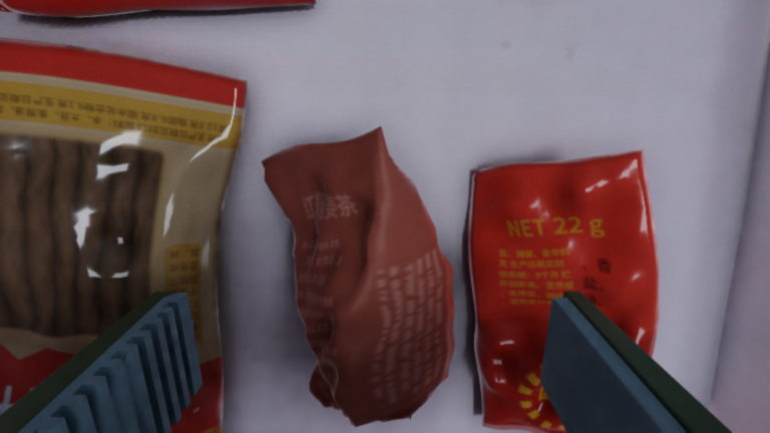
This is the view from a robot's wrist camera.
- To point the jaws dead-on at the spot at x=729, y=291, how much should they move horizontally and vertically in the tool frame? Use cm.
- Shift 14.7 cm right and 2.5 cm down.
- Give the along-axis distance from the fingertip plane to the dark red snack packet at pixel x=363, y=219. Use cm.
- Around 1.6 cm forward.
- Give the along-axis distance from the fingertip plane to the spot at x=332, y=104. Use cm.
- Around 5.1 cm forward.
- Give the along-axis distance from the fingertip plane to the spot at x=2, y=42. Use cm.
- Around 3.2 cm forward.
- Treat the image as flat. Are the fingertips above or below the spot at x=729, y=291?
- The fingertips appear below the spot at x=729, y=291 in the image.
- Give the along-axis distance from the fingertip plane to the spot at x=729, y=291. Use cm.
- Around 6.9 cm forward.
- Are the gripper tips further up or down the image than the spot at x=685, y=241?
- In the image, the gripper tips appear further down.
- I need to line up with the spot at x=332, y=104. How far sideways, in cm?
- Close to 1.3 cm left.
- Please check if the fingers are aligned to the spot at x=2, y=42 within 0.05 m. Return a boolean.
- false
